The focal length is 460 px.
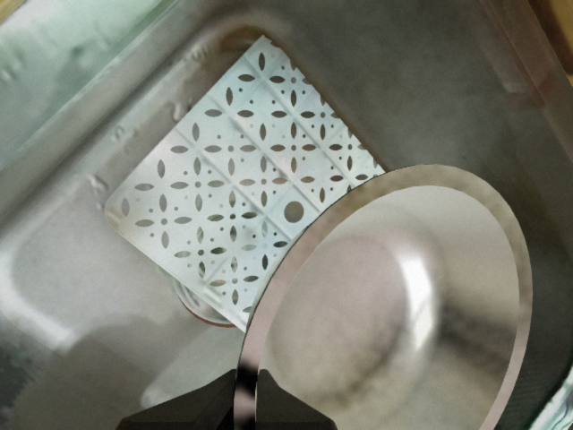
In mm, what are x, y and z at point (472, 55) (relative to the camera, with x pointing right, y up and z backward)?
(106, 91, -260)

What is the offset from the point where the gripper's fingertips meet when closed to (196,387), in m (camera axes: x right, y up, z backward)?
(-0.063, -0.081, -0.212)

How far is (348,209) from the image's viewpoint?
172 millimetres

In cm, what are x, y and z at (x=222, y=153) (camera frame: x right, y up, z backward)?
(-5.1, 4.9, -36.4)

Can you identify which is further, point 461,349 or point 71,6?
point 461,349

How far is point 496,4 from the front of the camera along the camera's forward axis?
9.18 inches

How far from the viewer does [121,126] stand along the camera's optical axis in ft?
1.082

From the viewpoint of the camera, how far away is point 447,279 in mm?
261

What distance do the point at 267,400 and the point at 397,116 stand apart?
0.281m

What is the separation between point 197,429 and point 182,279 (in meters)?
0.263

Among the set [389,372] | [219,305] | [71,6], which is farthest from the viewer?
[219,305]

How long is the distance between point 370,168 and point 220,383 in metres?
0.303

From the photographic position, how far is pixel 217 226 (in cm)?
37.2

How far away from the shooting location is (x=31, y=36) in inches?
6.15

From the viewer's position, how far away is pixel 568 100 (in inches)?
10.54

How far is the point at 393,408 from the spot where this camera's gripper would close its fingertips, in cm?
11.4

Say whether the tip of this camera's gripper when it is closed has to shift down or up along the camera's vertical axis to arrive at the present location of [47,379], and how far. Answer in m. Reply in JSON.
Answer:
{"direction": "down", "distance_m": 0.045}

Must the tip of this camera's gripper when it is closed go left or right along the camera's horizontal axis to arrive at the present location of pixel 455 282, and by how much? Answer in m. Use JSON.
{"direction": "right", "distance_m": 0.110}

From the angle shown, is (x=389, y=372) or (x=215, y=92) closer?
(x=389, y=372)

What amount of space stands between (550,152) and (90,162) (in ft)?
1.011

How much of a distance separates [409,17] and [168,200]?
0.695 feet

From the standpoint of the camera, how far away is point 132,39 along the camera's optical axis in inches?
6.69

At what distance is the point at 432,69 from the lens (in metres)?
0.291

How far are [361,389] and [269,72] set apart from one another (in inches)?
9.72

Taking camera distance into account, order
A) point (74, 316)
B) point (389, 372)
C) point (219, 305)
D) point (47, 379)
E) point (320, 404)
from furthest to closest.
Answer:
1. point (219, 305)
2. point (74, 316)
3. point (47, 379)
4. point (389, 372)
5. point (320, 404)

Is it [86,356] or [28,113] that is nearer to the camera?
[28,113]

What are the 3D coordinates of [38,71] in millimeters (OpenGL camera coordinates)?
(-86, 50, -159)
